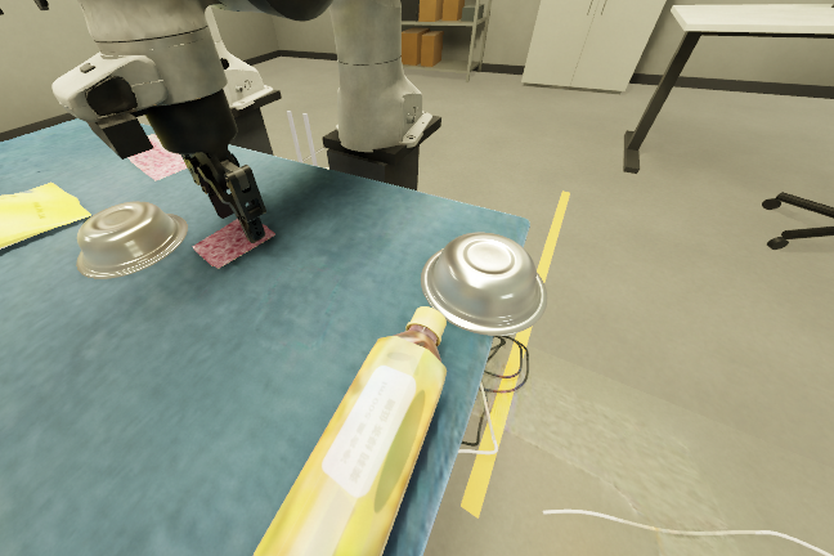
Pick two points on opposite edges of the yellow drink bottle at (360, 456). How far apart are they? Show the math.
Real size ≈ 5.9 cm
Edges: (322, 435), (407, 484)
Size in pixels = √((407 - 322)² + (484 - 435)²) = 98 px
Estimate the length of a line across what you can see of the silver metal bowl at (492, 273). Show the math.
Real size ≈ 11.1 cm
Edges: (458, 237), (506, 334)
Size in pixels = √((506 - 458)² + (334 - 237)²) = 108 px
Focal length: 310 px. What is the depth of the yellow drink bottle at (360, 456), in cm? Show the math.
Distance from the camera = focal length · real size / size in pixels = 310 · 5.9 / 98 = 18.7 cm
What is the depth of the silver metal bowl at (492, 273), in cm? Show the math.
Distance from the camera = focal length · real size / size in pixels = 310 · 11.1 / 108 = 31.9 cm
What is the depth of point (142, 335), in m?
0.324
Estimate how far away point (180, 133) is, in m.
0.286
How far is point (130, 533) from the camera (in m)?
0.208
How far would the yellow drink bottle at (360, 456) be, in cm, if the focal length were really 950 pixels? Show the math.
Distance from the camera = focal length · real size / size in pixels = 950 · 5.9 / 98 = 57.2 cm
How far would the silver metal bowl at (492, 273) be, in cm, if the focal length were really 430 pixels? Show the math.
Distance from the camera = focal length · real size / size in pixels = 430 · 11.1 / 108 = 44.2 cm
